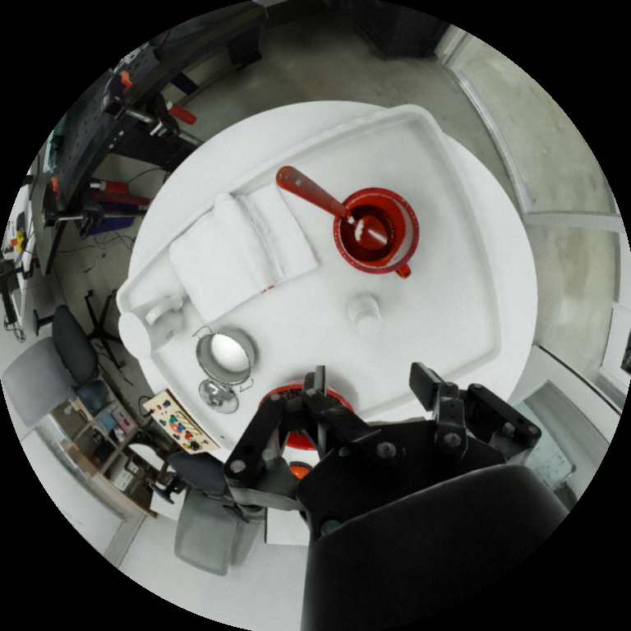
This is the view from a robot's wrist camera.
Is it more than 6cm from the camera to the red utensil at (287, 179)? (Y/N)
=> Y
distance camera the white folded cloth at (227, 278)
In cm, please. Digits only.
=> 30.1
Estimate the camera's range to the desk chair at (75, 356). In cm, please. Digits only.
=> 85.2
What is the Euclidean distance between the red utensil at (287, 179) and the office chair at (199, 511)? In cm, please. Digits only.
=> 179.8
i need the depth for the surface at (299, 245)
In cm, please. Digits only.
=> 29.0
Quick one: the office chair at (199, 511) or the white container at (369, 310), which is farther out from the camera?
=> office chair
